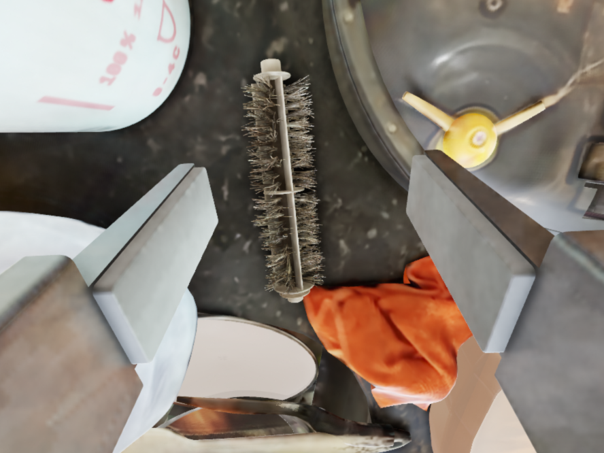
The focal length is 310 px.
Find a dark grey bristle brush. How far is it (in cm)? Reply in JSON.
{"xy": [288, 224], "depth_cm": 22.8}
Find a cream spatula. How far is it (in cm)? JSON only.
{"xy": [169, 450], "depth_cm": 25.5}
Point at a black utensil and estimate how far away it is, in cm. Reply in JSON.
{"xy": [374, 431], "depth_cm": 28.0}
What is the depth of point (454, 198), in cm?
6.1
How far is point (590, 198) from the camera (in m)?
0.161
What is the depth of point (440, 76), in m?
0.152
